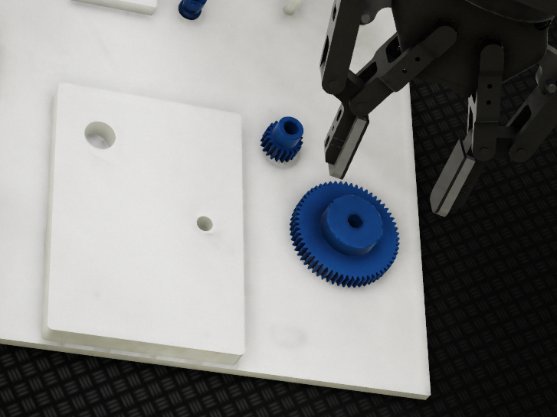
[request] What's the z-distance of the small blue gear seen at (289, 128) from the camera? Use meters. Format: JSON
[reply] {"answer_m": 1.049}
[request] Find the distance between the spot at pixel (544, 28) and the camera. Use meters. Format: JSON
[reply] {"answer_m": 0.933}
[request] How far into the scene is the large blue gear seen at (355, 225), counting from the camera? Use meters. Format: JSON
[reply] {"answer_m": 1.035}
[request] how far away is the large blue gear seen at (355, 225) from the small blue gear seen at (289, 128)
Use meters. Format: JSON
[reply] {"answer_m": 0.067}
[request] How far does the spot at pixel (526, 336) sit from the spot at pixel (510, 155)? Use meters. Format: JSON
[reply] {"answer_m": 0.143}
[request] Between the spot at pixel (123, 101) and the spot at pixel (494, 294), what's the distance? Use meters. Format: JSON
[reply] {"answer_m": 0.241}
